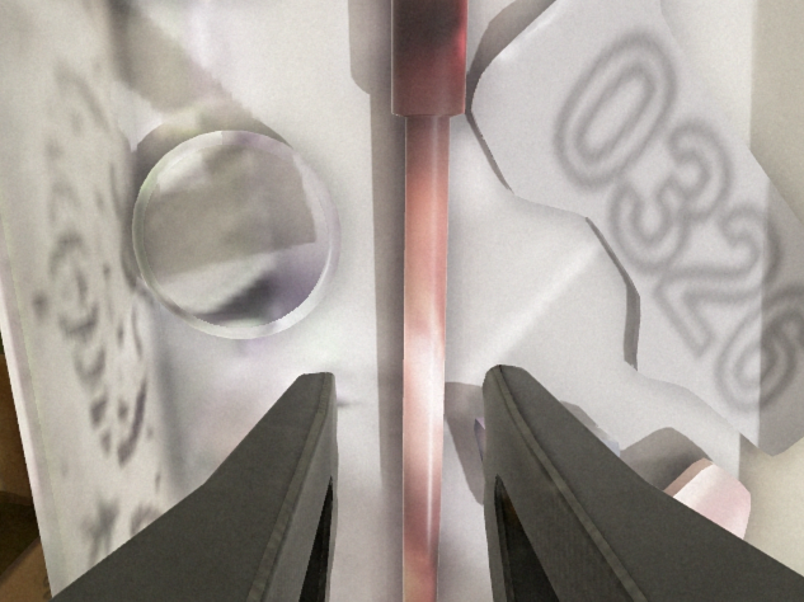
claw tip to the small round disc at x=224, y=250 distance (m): 0.052
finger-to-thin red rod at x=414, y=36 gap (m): 0.061
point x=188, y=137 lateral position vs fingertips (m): left by 0.040
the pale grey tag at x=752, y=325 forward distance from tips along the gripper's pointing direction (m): 0.037
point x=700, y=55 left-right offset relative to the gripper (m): right by 0.054
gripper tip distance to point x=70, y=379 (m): 0.052
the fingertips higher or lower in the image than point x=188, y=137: lower
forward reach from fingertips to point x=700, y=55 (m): 0.057
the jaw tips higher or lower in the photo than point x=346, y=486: higher
